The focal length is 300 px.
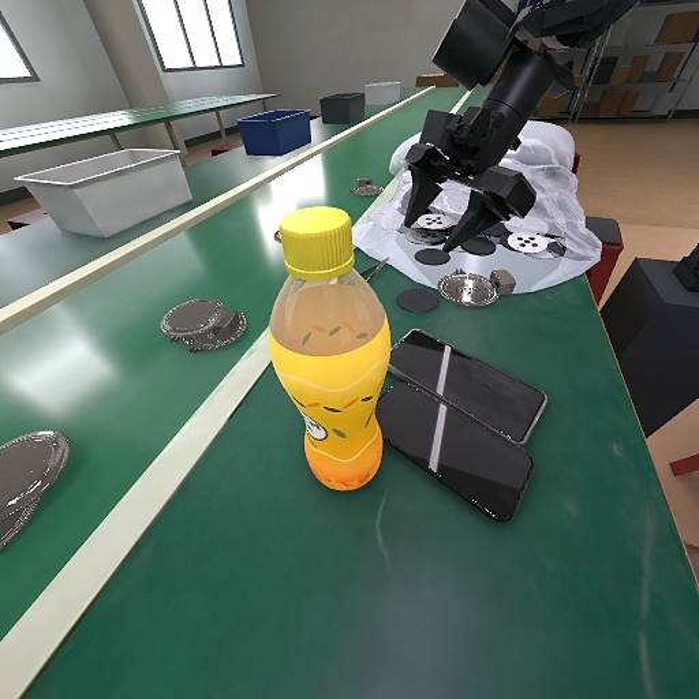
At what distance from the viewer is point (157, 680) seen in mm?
183

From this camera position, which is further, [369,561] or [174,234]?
[174,234]

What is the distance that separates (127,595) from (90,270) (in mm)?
588

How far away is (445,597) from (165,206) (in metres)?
0.970

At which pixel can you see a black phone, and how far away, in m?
(486, 397), 0.306 m

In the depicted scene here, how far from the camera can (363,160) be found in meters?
1.152

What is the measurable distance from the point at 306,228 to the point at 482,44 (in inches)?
13.87

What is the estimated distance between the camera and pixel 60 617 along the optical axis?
0.203 m

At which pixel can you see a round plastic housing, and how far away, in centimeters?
(471, 290), 45.8 centimeters

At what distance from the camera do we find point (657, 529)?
226 millimetres

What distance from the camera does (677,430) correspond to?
1061mm

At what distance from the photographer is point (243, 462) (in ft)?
0.924

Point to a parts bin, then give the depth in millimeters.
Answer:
(100,187), 640 millimeters

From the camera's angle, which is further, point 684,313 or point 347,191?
point 347,191

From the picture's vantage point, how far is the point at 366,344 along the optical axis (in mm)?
143

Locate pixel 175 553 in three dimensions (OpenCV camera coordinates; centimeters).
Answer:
(-13.6, 15.9, 23.1)

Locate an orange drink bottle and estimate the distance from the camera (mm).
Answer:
[340, 333], 136 mm

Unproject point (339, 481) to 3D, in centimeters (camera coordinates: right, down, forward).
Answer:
(-0.8, 10.4, 23.3)

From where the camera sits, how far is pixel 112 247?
2.135 feet

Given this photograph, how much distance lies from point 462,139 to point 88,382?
52.9 cm

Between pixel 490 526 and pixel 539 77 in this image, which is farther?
pixel 539 77
